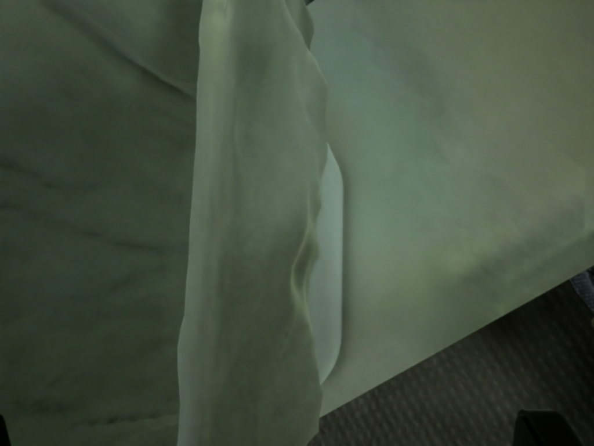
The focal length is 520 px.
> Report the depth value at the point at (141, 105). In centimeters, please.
34.2
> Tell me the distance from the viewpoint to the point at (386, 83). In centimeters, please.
41.7
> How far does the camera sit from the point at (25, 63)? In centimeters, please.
27.7
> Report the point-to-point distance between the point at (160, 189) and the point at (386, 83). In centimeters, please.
19.7
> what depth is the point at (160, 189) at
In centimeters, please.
38.8
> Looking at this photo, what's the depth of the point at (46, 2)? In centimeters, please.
25.7
